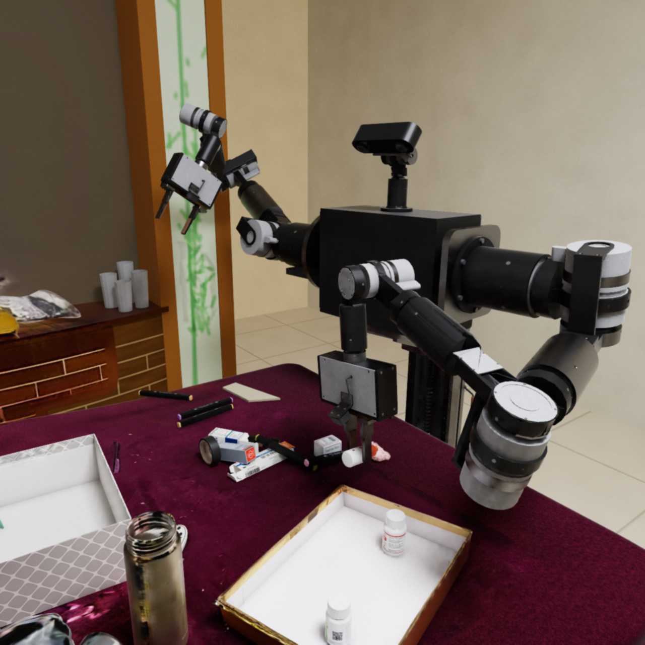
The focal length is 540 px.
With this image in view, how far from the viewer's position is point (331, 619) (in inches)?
26.10

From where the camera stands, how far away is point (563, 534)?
2.906 feet

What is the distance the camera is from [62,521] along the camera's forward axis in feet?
2.95

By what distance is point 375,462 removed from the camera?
3.591 feet

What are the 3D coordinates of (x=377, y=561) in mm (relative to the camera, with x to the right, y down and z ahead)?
(84, 365, 820)

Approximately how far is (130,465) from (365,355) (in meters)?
0.55

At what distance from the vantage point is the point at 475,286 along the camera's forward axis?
1018 millimetres

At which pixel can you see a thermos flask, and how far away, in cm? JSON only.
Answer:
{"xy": [152, 532], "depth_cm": 65.4}

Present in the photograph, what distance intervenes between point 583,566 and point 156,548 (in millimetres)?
632

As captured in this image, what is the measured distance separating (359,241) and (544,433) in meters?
0.68

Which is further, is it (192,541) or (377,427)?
(377,427)

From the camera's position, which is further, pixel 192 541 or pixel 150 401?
pixel 150 401

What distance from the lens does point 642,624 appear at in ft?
2.38

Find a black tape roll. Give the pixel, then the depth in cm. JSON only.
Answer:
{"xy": [206, 457], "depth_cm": 109.1}

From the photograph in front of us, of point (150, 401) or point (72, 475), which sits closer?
point (72, 475)

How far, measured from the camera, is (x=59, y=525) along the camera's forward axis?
2.913ft

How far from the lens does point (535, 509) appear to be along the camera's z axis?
3.113 feet

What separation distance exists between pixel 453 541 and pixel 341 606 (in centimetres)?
25.7

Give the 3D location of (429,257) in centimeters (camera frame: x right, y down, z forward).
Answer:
(21.1, -12.8, 105.6)
